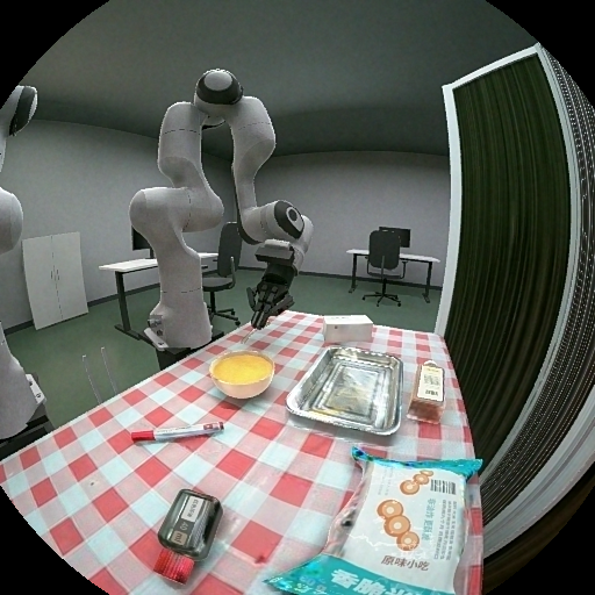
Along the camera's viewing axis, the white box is 24.7 inches out.
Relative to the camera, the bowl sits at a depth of 15.3 inches.
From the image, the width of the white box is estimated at 2.8 inches.
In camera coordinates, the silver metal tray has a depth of 15.1 inches.
